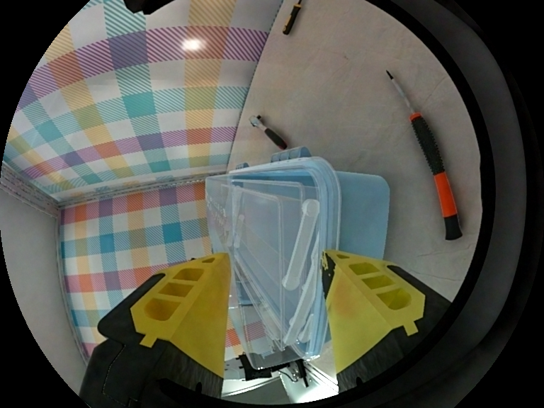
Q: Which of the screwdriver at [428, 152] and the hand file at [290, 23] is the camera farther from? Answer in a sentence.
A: Measured from the camera, the farther of the screwdriver at [428, 152] and the hand file at [290, 23] is the hand file.
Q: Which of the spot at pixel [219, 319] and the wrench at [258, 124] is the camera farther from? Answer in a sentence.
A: Measured from the camera, the farther of the spot at pixel [219, 319] and the wrench at [258, 124] is the wrench at [258, 124].
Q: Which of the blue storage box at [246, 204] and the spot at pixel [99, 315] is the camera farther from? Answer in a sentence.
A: Measured from the camera, the farther of the blue storage box at [246, 204] and the spot at pixel [99, 315] is the spot at pixel [99, 315].
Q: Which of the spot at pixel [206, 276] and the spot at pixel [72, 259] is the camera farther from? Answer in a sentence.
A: Measured from the camera, the farther of the spot at pixel [206, 276] and the spot at pixel [72, 259] is the spot at pixel [72, 259].
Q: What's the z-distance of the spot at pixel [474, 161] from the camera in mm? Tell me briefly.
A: The depth of the spot at pixel [474, 161] is 70 mm.
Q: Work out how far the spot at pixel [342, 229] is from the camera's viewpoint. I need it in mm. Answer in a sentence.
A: From the viewpoint of this photo, the spot at pixel [342, 229] is 103 mm away.
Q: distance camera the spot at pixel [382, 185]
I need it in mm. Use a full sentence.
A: The distance from the camera to the spot at pixel [382, 185] comes out to 120 mm.
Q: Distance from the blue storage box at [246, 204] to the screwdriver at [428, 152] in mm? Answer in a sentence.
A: From the screwdriver at [428, 152] to the blue storage box at [246, 204] it is 126 mm.
